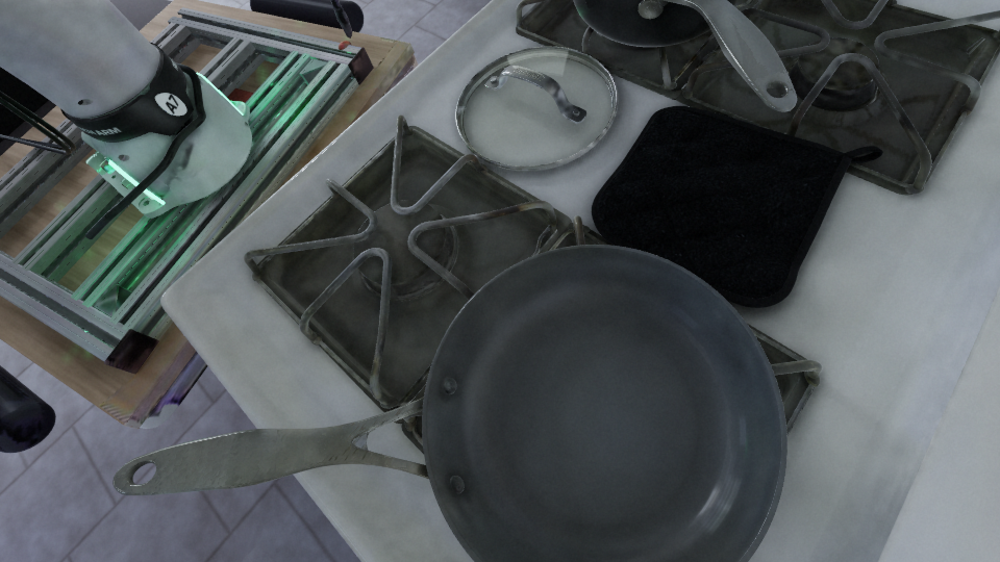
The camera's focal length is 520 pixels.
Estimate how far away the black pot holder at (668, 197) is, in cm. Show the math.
Actual size ≈ 16.8 cm
Edges: (635, 142), (817, 231)
Size in pixels = sqrt((817 - 635)^2 + (231 - 142)^2) = 203 px
Depth = focal length * actual size / size in pixels = 520 * 16.8 / 203 = 43.0 cm
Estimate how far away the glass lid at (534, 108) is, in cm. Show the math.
Actual size ≈ 16.9 cm
Edges: (457, 128), (617, 88)
Size in pixels = sqrt((617 - 457)^2 + (128 - 88)^2) = 165 px
Depth = focal length * actual size / size in pixels = 520 * 16.9 / 165 = 53.3 cm
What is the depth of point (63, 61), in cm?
48.2
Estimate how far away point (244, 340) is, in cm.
45.7
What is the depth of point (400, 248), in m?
0.47
